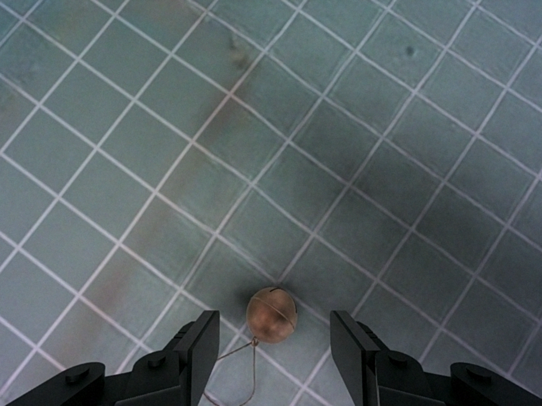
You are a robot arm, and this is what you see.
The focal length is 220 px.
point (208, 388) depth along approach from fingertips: 28 millimeters
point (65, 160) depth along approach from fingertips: 26 millimeters
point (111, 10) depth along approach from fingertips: 26 millimeters
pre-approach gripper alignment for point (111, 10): 107 millimeters left; 193 millimeters up
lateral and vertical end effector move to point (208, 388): 38 millimeters left; 44 millimeters down
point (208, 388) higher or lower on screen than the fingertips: lower
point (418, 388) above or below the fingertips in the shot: below
